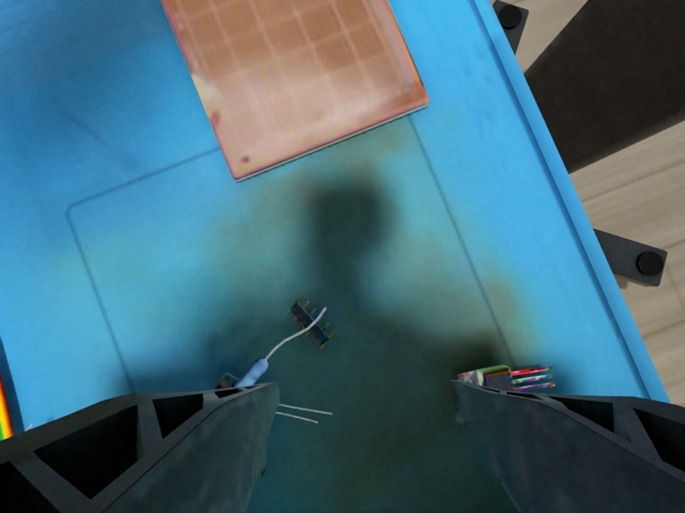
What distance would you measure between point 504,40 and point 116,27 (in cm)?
13.5

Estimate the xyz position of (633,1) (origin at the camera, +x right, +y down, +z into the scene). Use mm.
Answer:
(201, -176, 236)

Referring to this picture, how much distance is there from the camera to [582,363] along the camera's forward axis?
0.11 m

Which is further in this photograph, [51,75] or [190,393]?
[51,75]

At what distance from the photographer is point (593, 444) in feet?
0.13

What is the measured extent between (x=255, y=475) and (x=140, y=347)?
6.9 centimetres

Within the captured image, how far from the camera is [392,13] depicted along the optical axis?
0.384ft

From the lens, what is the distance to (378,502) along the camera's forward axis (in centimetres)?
10.9

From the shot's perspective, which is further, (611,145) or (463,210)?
(611,145)

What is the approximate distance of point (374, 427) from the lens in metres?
0.11

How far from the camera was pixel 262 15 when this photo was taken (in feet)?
0.38

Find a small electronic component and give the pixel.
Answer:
[505,382]

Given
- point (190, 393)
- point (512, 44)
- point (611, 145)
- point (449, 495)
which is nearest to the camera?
point (190, 393)

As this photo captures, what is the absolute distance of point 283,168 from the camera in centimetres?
11.6

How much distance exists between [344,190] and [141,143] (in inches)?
2.79

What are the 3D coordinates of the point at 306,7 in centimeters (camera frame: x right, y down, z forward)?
(-1.2, -8.5, 11.7)

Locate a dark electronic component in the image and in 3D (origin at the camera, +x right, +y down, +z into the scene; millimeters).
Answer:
[301, 314], at (-13, 19, 109)

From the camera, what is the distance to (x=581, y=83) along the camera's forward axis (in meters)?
0.30

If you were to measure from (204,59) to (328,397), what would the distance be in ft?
0.39

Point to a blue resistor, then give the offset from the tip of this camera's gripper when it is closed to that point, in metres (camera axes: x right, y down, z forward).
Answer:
(261, 367), offset (-0.030, -0.009, 0.012)
